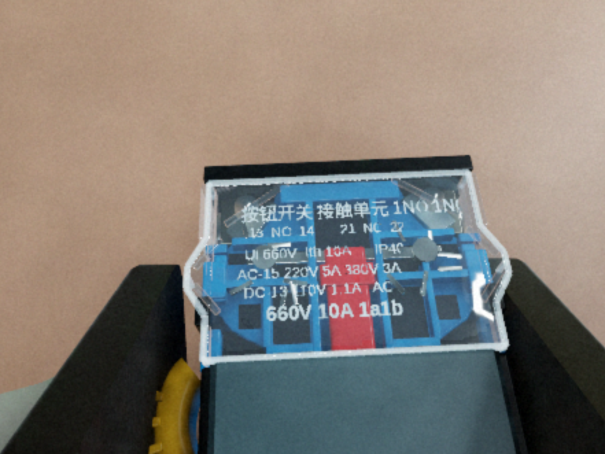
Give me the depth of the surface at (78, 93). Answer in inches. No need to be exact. ~6 in
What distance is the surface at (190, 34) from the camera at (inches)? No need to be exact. ~6 in
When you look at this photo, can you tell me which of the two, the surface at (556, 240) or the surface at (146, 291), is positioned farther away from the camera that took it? the surface at (556, 240)
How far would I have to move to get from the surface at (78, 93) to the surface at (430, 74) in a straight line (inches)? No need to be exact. ~4 in
